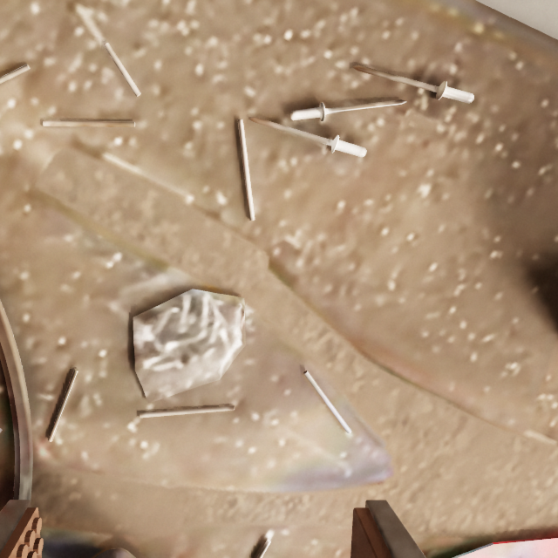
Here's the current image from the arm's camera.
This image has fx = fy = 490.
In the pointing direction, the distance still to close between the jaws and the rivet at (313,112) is 6.9 cm.
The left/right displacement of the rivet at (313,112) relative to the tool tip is 3.7 cm right.
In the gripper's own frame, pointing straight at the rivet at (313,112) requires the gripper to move up.
